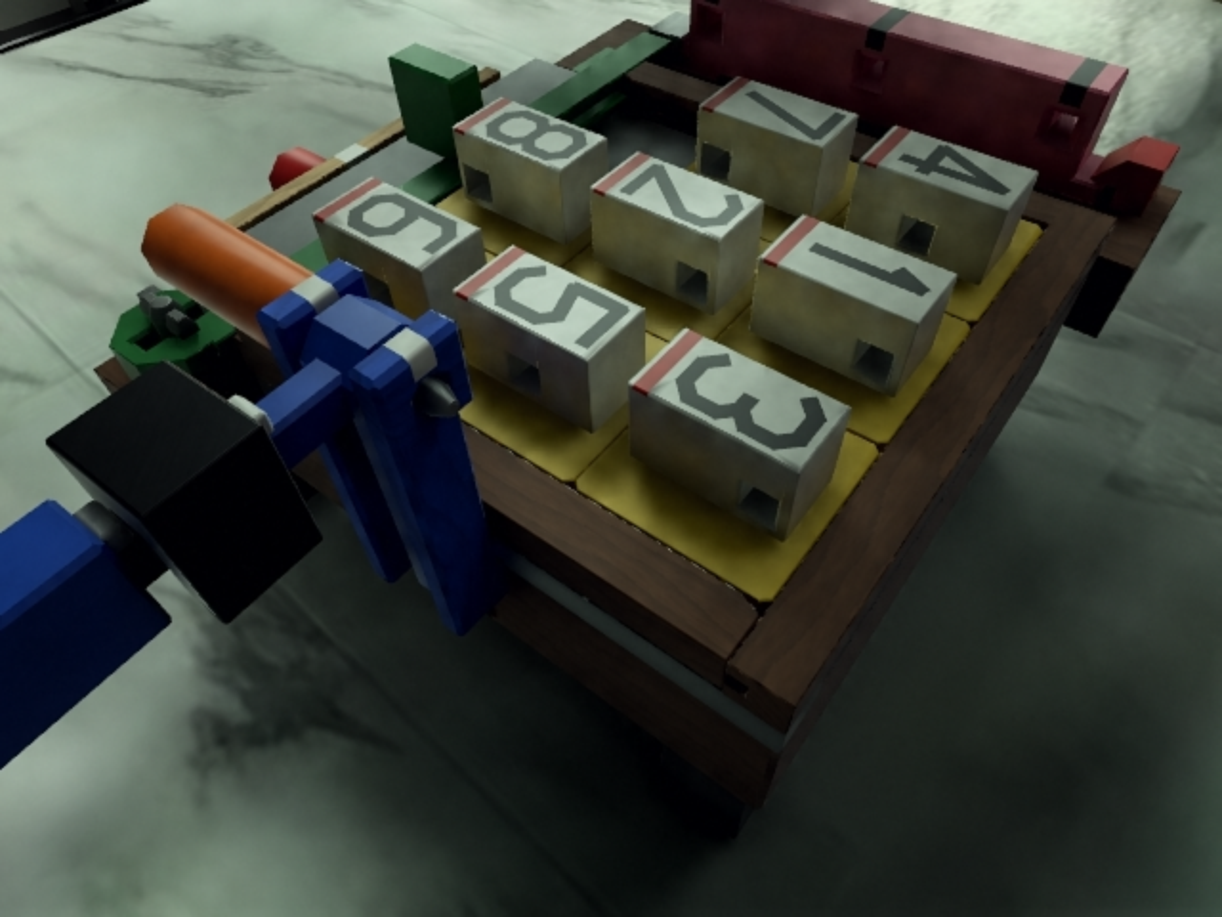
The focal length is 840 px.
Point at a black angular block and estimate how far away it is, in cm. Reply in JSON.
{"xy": [214, 457], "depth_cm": 11.3}
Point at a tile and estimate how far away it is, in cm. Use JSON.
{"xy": [684, 472], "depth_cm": 17.0}
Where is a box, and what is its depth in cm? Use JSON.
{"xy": [776, 702], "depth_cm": 14.6}
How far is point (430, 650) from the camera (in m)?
0.256
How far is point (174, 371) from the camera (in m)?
0.124
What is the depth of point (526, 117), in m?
0.226
